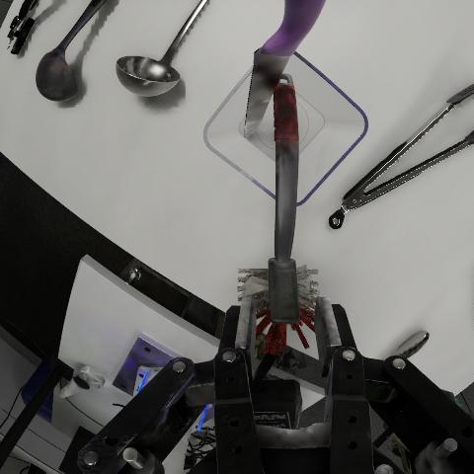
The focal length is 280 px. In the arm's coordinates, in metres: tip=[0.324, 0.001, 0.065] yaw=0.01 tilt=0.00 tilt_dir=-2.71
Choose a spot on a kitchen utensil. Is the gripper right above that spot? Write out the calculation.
Kitchen utensil: at (276, 282)
Where the gripper would land: (282, 235)
Gap right in the image ≈ -0.004 m
Gap up in the image ≈ -0.033 m
Image right, in the arm's axes = (cos(yaw), sin(yaw)) = (cos(0.01), sin(0.01)) = (1.000, 0.010)
Image up, in the arm's axes = (-sin(yaw), cos(yaw)) = (-0.010, 1.000)
Move = gap right × image right + gap up × image up = -0.004 × (1.000, 0.010) + (-0.033) × (-0.010, 1.000) = (-0.004, -0.033) m
Target = tip + move = (0.324, 0.001) + (-0.004, -0.033) = (0.320, -0.032) m
Length of the move = √((-0.004)² + (-0.033)²) = 0.033 m
Lined up (within 0.02 m)? 0.033 ≥ 0.02, so no
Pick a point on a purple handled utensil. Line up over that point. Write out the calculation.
Purple handled utensil: at (261, 84)
Where the gripper would land: (282, 235)
Gap right in the image ≈ -0.019 m
Gap up in the image ≈ 0.126 m
Image right, in the arm's axes = (cos(yaw), sin(yaw)) = (cos(0.01), sin(0.01)) = (1.000, 0.010)
Image up, in the arm's axes = (-sin(yaw), cos(yaw)) = (-0.010, 1.000)
Move = gap right × image right + gap up × image up = -0.019 × (1.000, 0.010) + 0.126 × (-0.010, 1.000) = (-0.020, 0.126) m
Target = tip + move = (0.324, 0.001) + (-0.020, 0.126) = (0.304, 0.127) m
Length of the move = √((-0.020)² + 0.126²) = 0.128 m
Lined up already (within 0.02 m)? 0.128 ≥ 0.02, so no
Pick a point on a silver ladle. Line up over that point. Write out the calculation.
Silver ladle: at (132, 68)
Where the gripper would land: (282, 235)
Gap right in the image ≈ -0.202 m
Gap up in the image ≈ 0.183 m
Image right, in the arm's axes = (cos(yaw), sin(yaw)) = (cos(0.01), sin(0.01)) = (1.000, 0.010)
Image up, in the arm's axes = (-sin(yaw), cos(yaw)) = (-0.010, 1.000)
Move = gap right × image right + gap up × image up = -0.202 × (1.000, 0.010) + 0.183 × (-0.010, 1.000) = (-0.204, 0.181) m
Target = tip + move = (0.324, 0.001) + (-0.204, 0.181) = (0.120, 0.182) m
Length of the move = √((-0.204)² + 0.181²) = 0.273 m
Lined up already (within 0.02 m)? 0.273 ≥ 0.02, so no
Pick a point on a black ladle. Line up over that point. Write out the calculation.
Black ladle: at (50, 87)
Where the gripper would land: (282, 235)
Gap right in the image ≈ -0.331 m
Gap up in the image ≈ 0.182 m
Image right, in the arm's axes = (cos(yaw), sin(yaw)) = (cos(0.01), sin(0.01)) = (1.000, 0.010)
Image up, in the arm's axes = (-sin(yaw), cos(yaw)) = (-0.010, 1.000)
Move = gap right × image right + gap up × image up = -0.331 × (1.000, 0.010) + 0.182 × (-0.010, 1.000) = (-0.333, 0.179) m
Target = tip + move = (0.324, 0.001) + (-0.333, 0.179) = (-0.009, 0.180) m
Length of the move = √((-0.333)² + 0.179²) = 0.378 m
Lined up already (within 0.02 m)? 0.378 ≥ 0.02, so no
